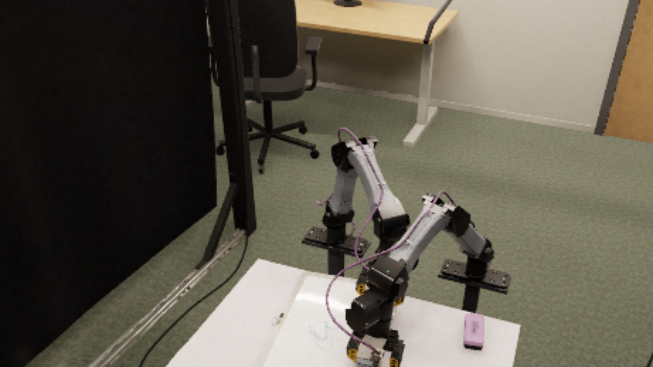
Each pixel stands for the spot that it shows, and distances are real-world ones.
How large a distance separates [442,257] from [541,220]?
0.67 m

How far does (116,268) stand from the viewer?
2441 mm

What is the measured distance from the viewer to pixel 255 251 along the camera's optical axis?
2839 mm

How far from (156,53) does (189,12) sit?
229 millimetres

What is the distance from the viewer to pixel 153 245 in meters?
2.63

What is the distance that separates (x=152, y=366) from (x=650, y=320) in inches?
80.87

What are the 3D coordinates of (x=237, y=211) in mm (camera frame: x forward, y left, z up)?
(2878, 432, -140)

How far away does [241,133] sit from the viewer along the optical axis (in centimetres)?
265.3

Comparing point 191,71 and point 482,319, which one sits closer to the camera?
point 482,319

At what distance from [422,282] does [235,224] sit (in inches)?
38.26

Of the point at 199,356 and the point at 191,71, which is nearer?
the point at 199,356

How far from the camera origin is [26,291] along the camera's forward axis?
79.27 inches

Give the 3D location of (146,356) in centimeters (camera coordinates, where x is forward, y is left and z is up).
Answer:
(225.9, 68.5, -66.3)

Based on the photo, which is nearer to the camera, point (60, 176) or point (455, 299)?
point (60, 176)

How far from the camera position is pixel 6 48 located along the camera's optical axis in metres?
1.75

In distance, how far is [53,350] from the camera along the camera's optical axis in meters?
2.31

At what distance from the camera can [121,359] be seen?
2.26m
